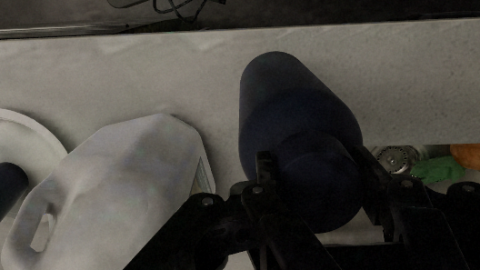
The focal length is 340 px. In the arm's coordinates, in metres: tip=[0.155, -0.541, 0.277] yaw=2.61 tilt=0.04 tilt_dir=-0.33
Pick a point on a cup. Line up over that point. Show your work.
Cup: pixel (11, 184)
Where the gripper would land: (283, 83)
Offset right in the picture ≈ -0.340 m
Offset up in the picture ≈ -0.120 m
Picture right, in the arm's axes = (cos(yaw), sin(yaw)) = (cos(2.61), sin(2.61)) = (-0.862, 0.507)
Picture up, in the arm's axes = (-sin(yaw), cos(yaw)) = (-0.507, -0.862)
Move = offset right × picture right + offset up × picture up = -0.340 × (-0.862, 0.507) + (-0.120) × (-0.507, -0.862) = (0.354, -0.069) m
Target = tip + move = (0.155, -0.541) + (0.354, -0.069) = (0.509, -0.610) m
Length of the move = √(0.354² + (-0.069)²) = 0.361 m
Lined up before moving (within 0.02 m)? 0.361 ≥ 0.02, so no
